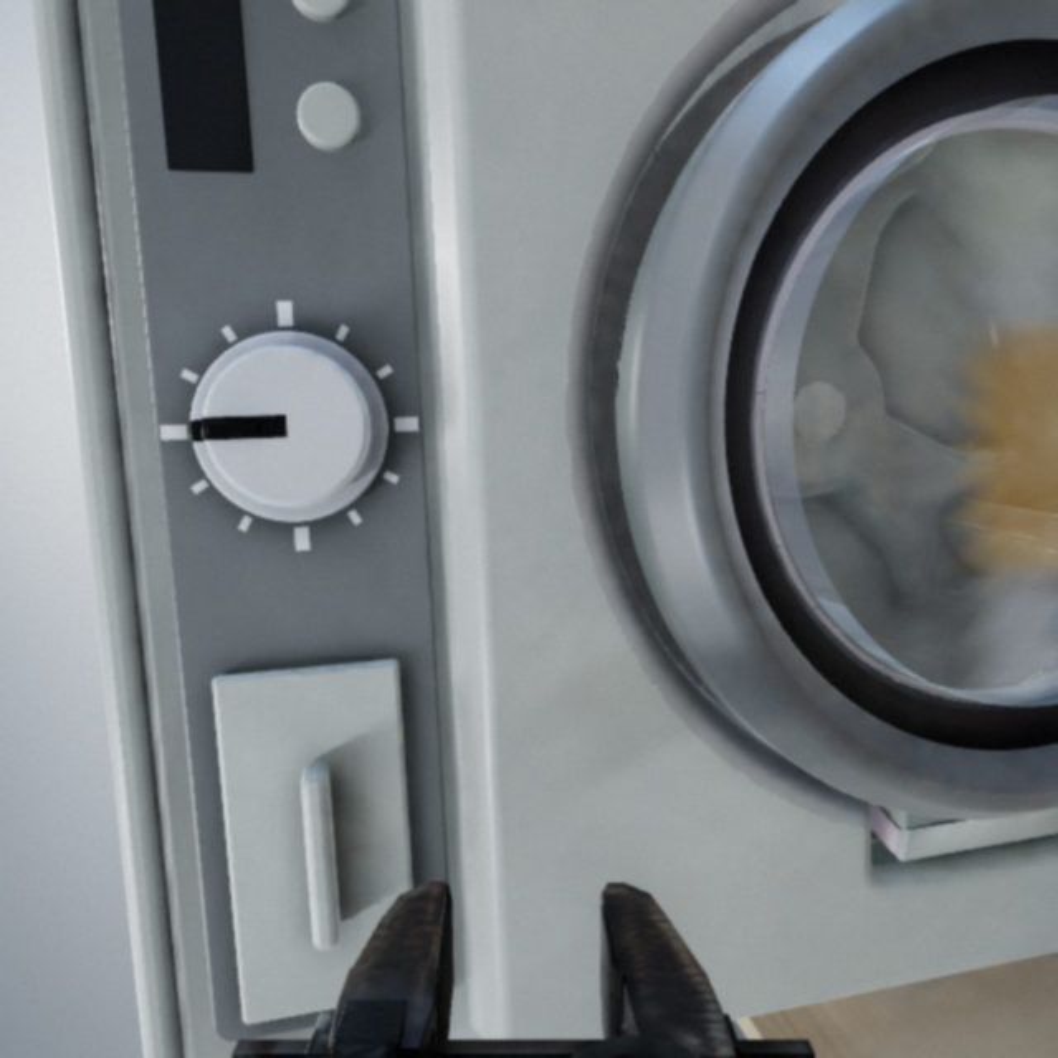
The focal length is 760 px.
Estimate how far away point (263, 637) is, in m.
0.21
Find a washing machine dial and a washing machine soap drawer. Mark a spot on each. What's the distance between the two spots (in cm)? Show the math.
Washing machine dial: at (276, 432), depth ≈ 18.4 cm
Washing machine soap drawer: at (324, 886), depth ≈ 20.1 cm
Gap across the image ≈ 11.9 cm
Depth gap = 20.1 - 18.4 = 1.7 cm
Straight-line distance = √(gap across the image² + depth gap²) = √(11.9² + 1.7²) = 12.0 cm
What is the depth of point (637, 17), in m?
0.20
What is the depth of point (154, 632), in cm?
20.3
